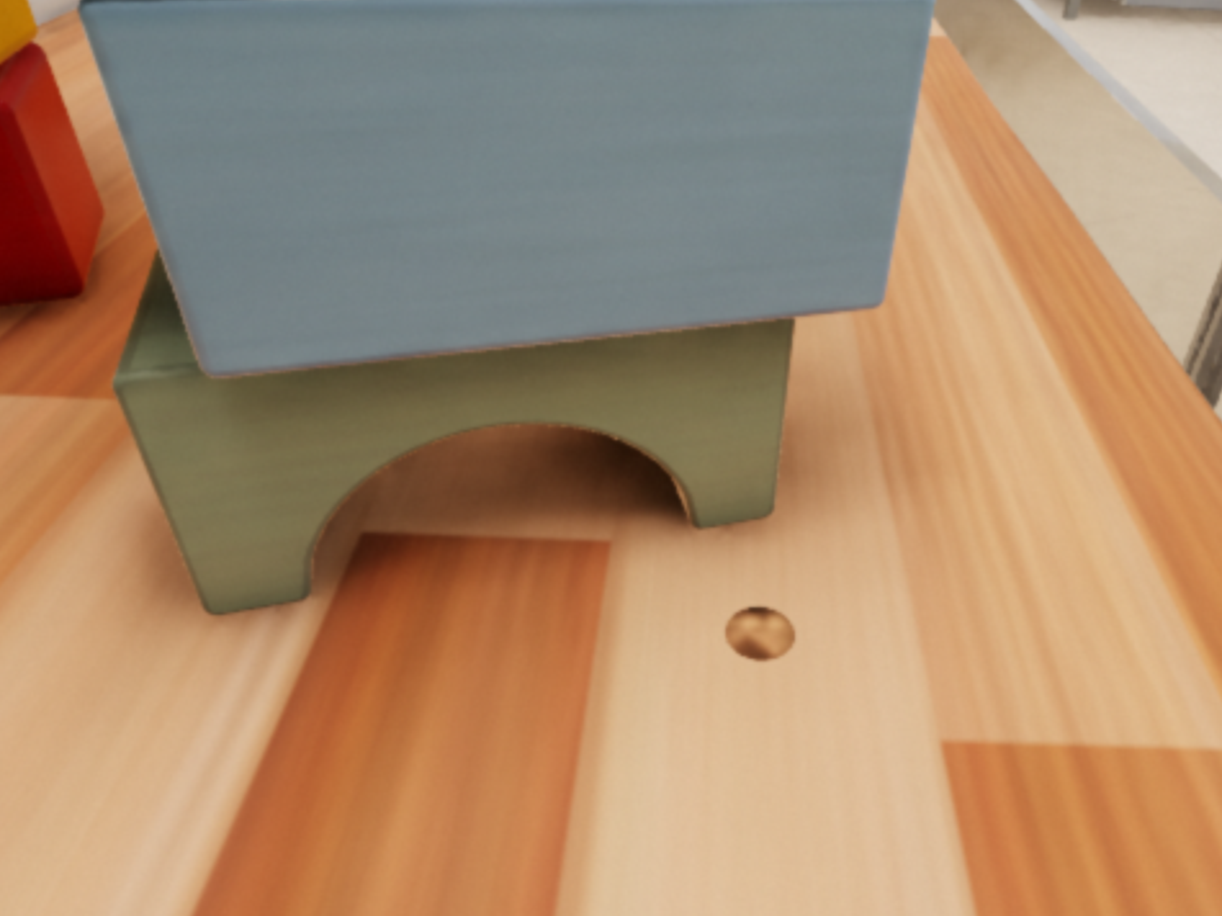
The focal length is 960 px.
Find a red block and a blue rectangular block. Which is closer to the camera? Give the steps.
Red block: pixel (21, 173), depth ~ 13.1 cm
Blue rectangular block: pixel (618, 158), depth ~ 7.5 cm
Compare the depths: 7.5 < 13.1
Closer: blue rectangular block
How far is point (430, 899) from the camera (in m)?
0.07
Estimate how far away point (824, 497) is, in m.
0.12
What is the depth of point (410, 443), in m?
0.09
